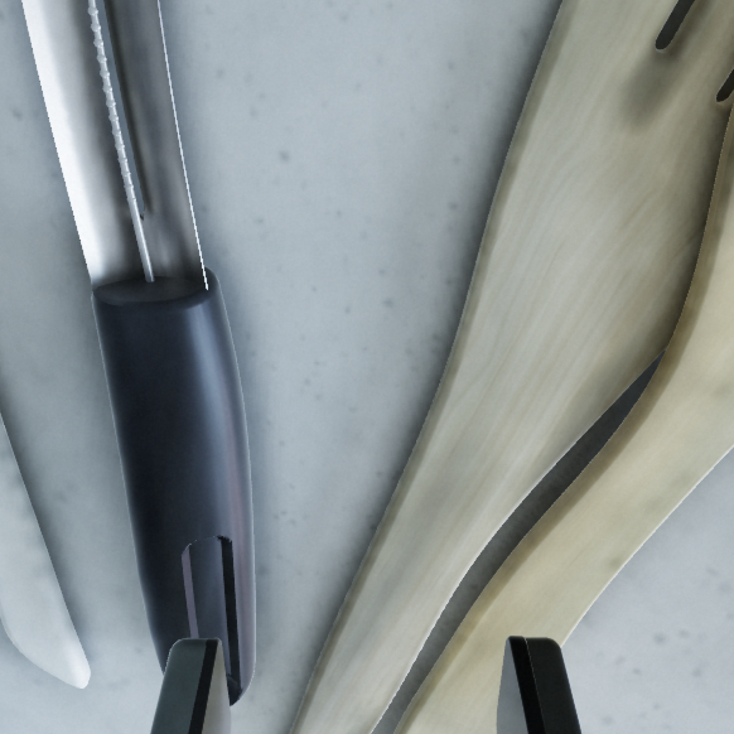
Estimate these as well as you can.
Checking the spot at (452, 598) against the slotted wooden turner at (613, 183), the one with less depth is the slotted wooden turner at (613, 183).
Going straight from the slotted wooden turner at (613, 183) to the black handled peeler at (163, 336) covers 3 inches.
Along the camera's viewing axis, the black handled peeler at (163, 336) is 6 inches out.
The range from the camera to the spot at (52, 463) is 8 inches.
